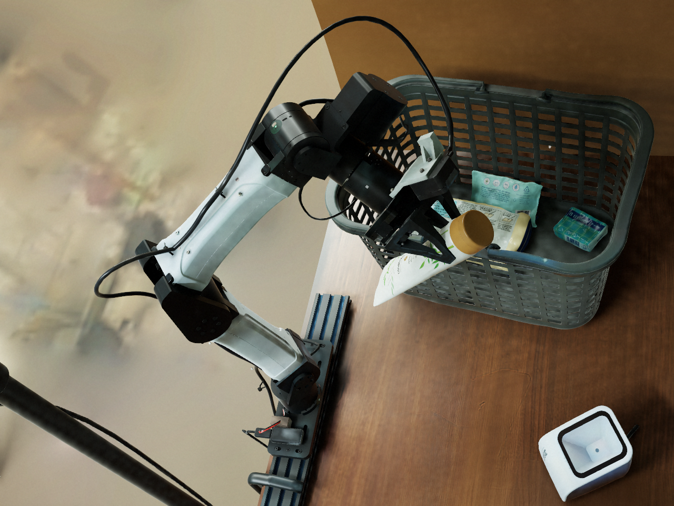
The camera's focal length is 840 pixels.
Give the depth of the white barcode scanner at pixel column 571, row 457 relative to the camera. Roughly is fine.
It's about 118 cm away.

Quick one: depth of the small tissue pack at pixel column 578, row 220? Roughly is fine.
Maybe 139 cm.

Give me the range from the camera to the dark grey plastic basket at pixel column 555, row 294. Roughly is fine.
About 121 cm from the camera.

